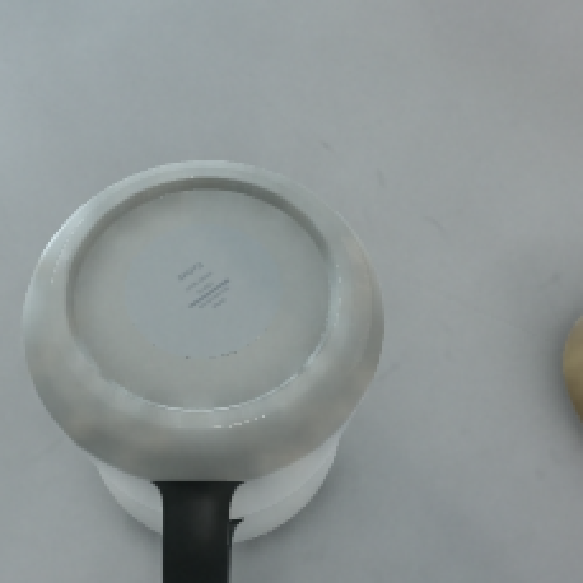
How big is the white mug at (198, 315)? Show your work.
Actual size ≈ 10.8 cm
Endpoints: (125, 178), (301, 508)
Apparent size = sqrt((301 - 125)^2 + (508 - 178)^2) = 374 px
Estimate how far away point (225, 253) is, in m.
0.14
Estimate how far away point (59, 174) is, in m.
0.27
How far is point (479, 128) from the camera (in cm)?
28.4
